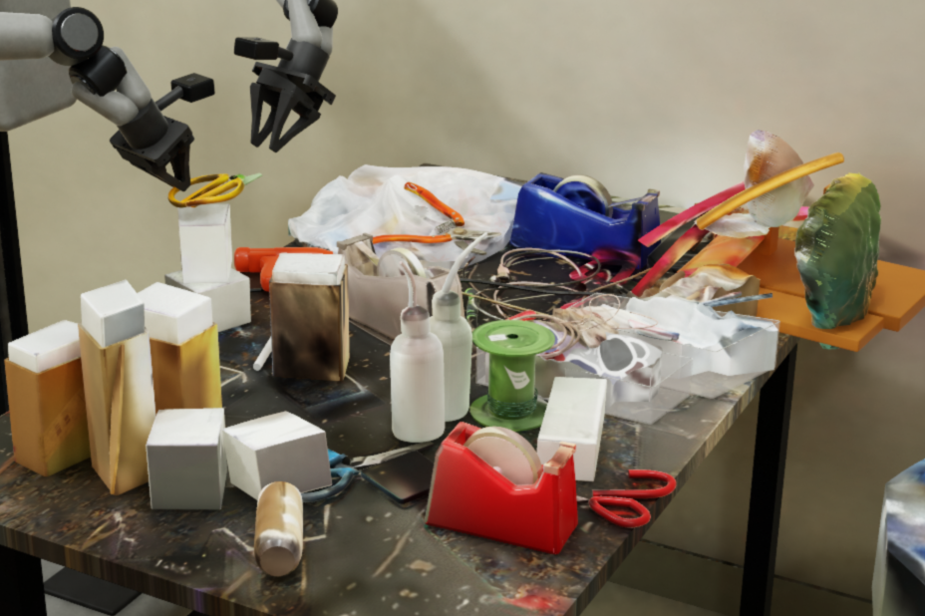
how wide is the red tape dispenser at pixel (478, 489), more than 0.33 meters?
no
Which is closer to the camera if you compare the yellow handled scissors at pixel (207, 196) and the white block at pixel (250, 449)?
white block
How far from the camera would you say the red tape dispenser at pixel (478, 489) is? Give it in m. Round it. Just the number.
1.7
